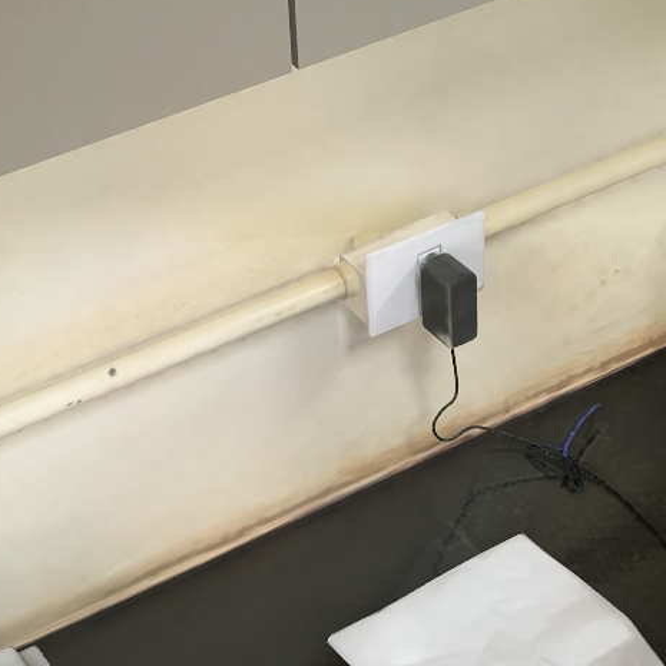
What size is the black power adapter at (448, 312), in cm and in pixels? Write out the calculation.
Actual size ≈ 7.4 cm
Edge pixels: (447, 253), (450, 347)
Apparent size = √((450 − 447)² + (347 − 253)²) = 94 px
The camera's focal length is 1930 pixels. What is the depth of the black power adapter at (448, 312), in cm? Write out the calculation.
Depth = focal length × actual size / apparent size = 1930 × 7.4 / 94 = 151.9 cm
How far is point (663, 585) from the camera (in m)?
1.584
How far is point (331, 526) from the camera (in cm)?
165.9
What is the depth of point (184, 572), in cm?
162.3
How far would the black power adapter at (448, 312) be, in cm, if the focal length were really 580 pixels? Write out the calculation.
Depth = focal length × actual size / apparent size = 580 × 7.4 / 94 = 45.7 cm
